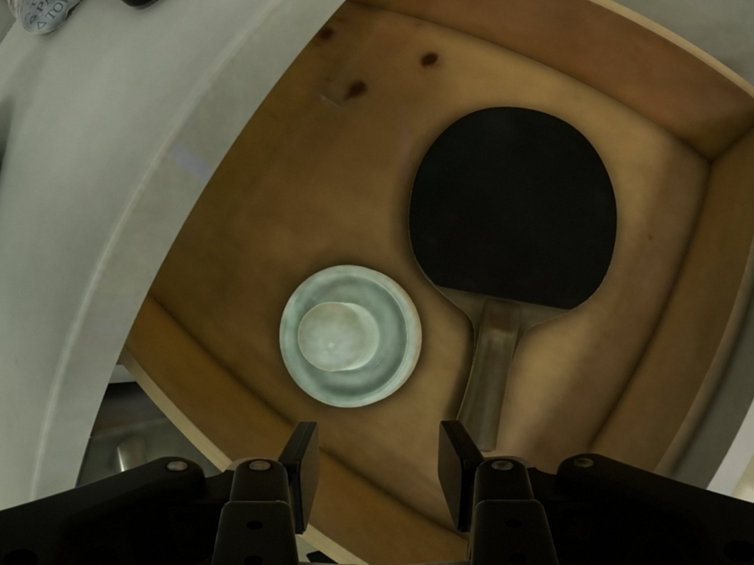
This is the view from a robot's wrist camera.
To reach the black paddle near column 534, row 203, how far do I go left or right, up or down, forward or back? Right: 111 millimeters, up: 115 millimeters, forward: 121 millimeters.
How far forward, along the gripper's axis, is the citrus juicer from the tips of the jaws? ~93 millimeters.
If we only count the gripper's forward direction, how far is point column 55, row 267 from the fingertips? ~28 millimeters.
Looking at the image, how far left or right of the fingertips is the citrus juicer? Left: 23 millimeters.
